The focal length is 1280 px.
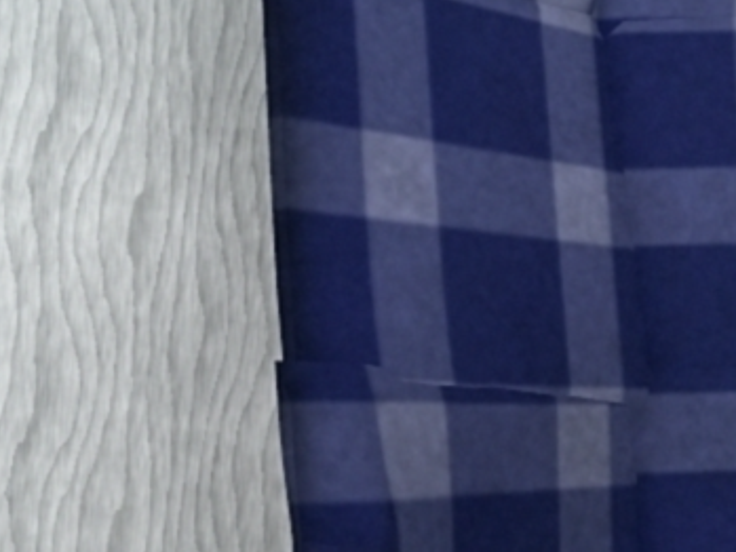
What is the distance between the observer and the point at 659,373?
232 mm

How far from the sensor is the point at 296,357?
0.186 meters

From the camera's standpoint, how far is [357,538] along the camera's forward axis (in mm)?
169

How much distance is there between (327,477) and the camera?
17.5 centimetres

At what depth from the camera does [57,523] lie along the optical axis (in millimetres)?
264

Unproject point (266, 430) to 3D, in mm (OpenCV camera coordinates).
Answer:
(-20, 31, 259)

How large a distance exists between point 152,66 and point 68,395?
0.229 ft

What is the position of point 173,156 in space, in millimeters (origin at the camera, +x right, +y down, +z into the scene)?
(-39, -24, 267)

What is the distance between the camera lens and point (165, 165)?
0.876ft

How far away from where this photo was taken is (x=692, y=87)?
0.238 meters

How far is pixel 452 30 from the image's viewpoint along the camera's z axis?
0.219 meters

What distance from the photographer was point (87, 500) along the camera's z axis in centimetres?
26.3

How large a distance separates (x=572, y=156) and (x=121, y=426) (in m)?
0.107

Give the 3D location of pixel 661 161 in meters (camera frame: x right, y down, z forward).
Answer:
(0.055, -0.021, 0.237)
